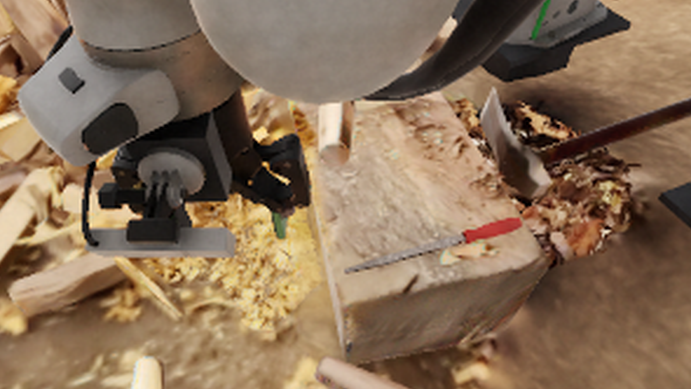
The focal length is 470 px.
Say the depth of the axe at pixel <516, 169>. Report lengths in centimeters. Return JSON.
=> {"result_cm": 69.1}
Guess how far the steel file at pixel <495, 230> is from the lens. Report lengths in centimeters. Return JSON.
=> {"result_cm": 51.5}
Distance of pixel <685, 216> from the lens in centimeters? Return JSON.
=> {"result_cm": 59.7}
Depth reading at pixel <216, 41> in centimeters? Return JSON.
=> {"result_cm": 15.4}
How far from the axe at pixel <516, 169> is pixel <408, 242> in centimeters? Return JSON.
=> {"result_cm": 25.3}
between pixel <165, 265> and pixel <408, 242> which is further from camera
Return JSON.
=> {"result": "pixel <165, 265>"}
More than 50 centimeters between the camera and pixel <382, 97>? Return JSON.
=> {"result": false}
Guess how far pixel <90, 174> is from the lens. Report lengths in centimeters. Return JSON.
=> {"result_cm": 27.1}
